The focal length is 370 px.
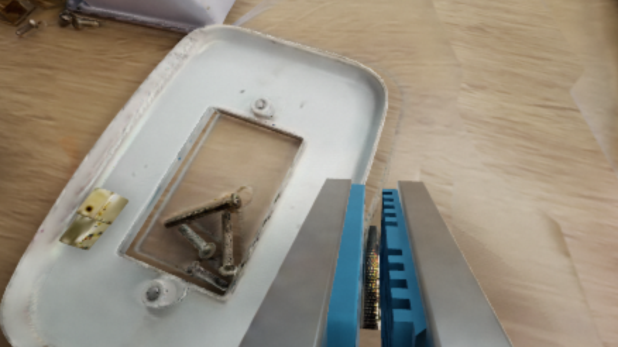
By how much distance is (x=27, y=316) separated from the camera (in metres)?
0.126

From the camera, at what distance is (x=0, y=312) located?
12.2 cm

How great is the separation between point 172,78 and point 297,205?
0.074 m

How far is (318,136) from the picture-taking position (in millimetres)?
135

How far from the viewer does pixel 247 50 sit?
6.10 inches

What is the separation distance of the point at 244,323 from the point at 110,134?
0.272 feet

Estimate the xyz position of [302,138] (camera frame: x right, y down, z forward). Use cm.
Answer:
(-0.1, -1.2, 13.5)

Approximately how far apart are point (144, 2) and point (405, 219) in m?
0.146

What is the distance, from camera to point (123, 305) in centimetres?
12.3

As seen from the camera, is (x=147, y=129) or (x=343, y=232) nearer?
(x=343, y=232)

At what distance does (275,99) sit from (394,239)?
0.100 metres

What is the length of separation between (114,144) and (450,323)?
0.140 metres

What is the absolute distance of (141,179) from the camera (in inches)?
5.49

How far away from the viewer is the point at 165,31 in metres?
0.166

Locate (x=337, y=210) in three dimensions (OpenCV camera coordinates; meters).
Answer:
(0.006, 0.007, 0.063)

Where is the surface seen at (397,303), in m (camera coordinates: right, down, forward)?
(0.010, 0.015, 0.040)

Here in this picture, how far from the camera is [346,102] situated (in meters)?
0.138

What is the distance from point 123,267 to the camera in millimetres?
128

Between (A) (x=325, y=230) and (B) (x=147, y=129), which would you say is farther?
(B) (x=147, y=129)
